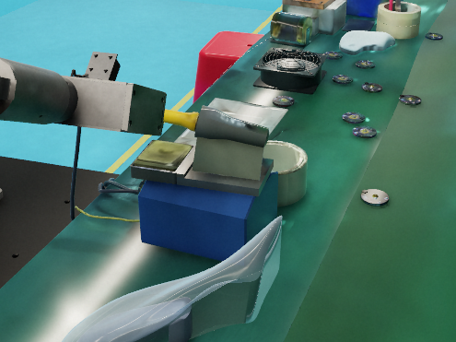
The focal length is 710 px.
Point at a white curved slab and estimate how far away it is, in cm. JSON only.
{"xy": [359, 42], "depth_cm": 155.6}
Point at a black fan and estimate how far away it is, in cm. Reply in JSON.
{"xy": [298, 65], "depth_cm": 137.6}
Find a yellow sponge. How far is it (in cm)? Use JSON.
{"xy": [163, 159], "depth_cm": 89.0}
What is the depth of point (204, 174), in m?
0.875
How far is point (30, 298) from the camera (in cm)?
80.9
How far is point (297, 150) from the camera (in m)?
1.030
